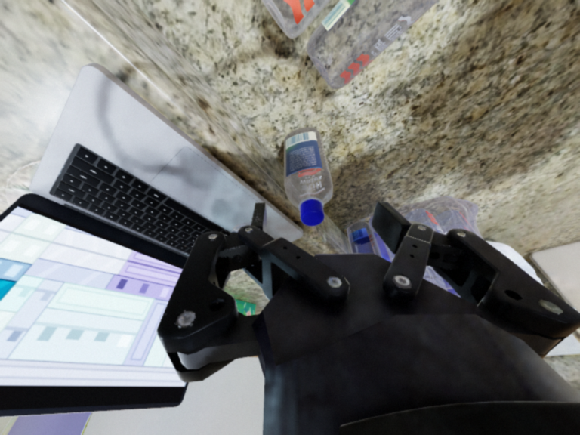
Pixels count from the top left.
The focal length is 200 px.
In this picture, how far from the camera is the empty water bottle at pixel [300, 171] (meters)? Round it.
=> 0.26m.
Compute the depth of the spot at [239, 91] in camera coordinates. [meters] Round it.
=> 0.30m.
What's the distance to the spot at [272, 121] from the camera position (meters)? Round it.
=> 0.33m.
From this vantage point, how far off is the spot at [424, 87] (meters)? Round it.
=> 0.30m.
